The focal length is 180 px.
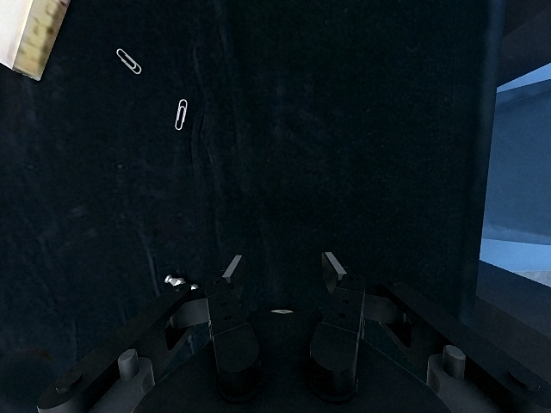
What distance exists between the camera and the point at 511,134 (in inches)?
10.83

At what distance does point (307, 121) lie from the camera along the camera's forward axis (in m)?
0.17

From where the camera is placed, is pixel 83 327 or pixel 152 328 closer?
pixel 152 328

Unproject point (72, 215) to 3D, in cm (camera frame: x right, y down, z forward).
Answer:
(-21.3, 0.9, 19.2)

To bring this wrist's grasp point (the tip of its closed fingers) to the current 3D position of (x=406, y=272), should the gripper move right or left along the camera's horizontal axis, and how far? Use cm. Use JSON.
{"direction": "right", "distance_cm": 12.2}

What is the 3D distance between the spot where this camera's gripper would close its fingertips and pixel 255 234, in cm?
4.9

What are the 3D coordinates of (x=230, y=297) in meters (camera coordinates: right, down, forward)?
(-0.020, 0.041, 0.082)

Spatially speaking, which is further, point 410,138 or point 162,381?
point 410,138

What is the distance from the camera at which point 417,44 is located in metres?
0.16

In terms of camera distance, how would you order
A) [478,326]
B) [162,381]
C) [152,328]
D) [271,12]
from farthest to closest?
[478,326], [271,12], [152,328], [162,381]

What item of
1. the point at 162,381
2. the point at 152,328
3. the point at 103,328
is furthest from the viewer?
the point at 103,328

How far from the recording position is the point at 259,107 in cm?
17.0

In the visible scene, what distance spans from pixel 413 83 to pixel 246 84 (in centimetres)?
14.7

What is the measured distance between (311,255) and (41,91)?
12.17 inches

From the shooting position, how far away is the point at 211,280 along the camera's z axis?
0.10m

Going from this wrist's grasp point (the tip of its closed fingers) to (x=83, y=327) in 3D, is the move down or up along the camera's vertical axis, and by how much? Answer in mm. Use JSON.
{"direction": "down", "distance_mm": 89}

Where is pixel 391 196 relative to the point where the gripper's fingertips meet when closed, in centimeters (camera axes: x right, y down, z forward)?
(10.2, -5.7, 2.4)

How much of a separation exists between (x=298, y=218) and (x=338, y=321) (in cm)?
11.8

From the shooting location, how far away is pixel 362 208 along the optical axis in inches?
6.90

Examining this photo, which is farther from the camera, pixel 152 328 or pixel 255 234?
pixel 255 234

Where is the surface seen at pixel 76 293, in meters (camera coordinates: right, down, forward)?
(-0.221, 0.097, 0.203)

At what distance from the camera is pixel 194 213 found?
185 mm

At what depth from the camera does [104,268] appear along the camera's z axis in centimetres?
19.7

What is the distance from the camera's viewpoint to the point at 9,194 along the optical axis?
19.3 centimetres

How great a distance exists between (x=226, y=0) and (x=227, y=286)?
233 mm

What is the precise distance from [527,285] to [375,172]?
387 mm

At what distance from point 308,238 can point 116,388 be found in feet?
0.49
